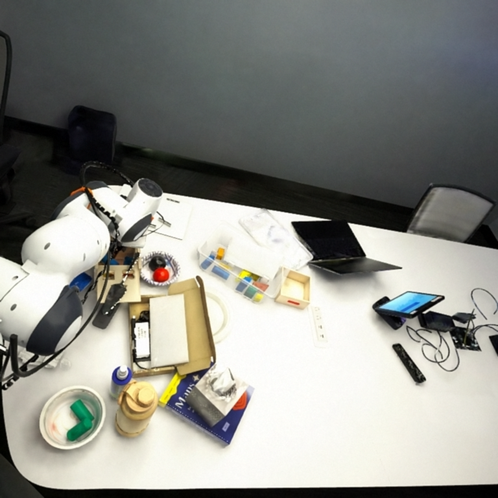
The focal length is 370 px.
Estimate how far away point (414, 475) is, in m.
1.227
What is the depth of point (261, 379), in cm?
124.8
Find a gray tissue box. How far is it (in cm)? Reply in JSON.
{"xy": [213, 406], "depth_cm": 98.1}
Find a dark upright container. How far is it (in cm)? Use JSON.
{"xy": [101, 129], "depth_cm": 236.6}
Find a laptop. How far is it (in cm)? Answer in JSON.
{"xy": [340, 238], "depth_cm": 179.8}
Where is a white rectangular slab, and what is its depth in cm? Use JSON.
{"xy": [163, 327], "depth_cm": 118.0}
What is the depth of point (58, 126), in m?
2.562
